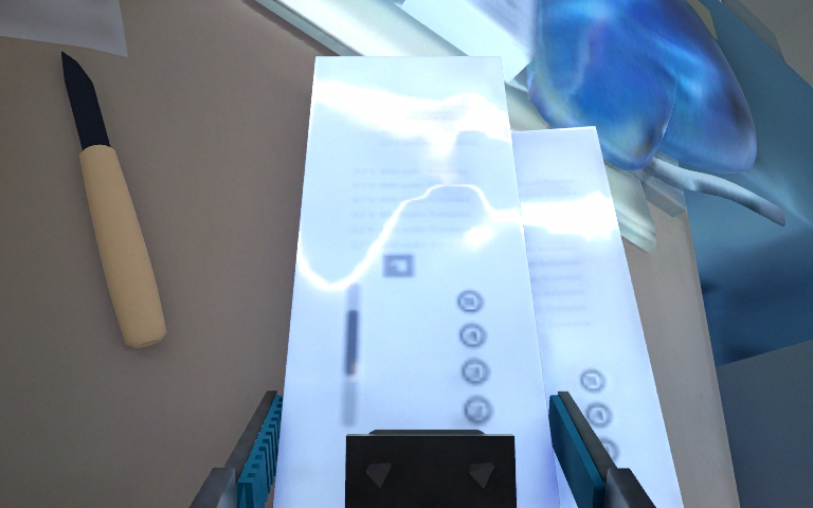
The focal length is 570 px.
1. What lateral offset do the fingertips have to make up to be aligned with the small knife? Answer in a sentence.
Relative to the jaws, the side-to-side position of the small knife is 11.1 cm to the left.
2. Determine whether the spot at pixel x=658, y=409 is positioned to the right of the gripper in the frame.
yes
3. What's the planar correction from the current tool axis to the spot at pixel x=588, y=366? Answer in a sentence.
To line the gripper up with the spot at pixel x=588, y=366, it should move 6.8 cm to the right and 0.5 cm up.
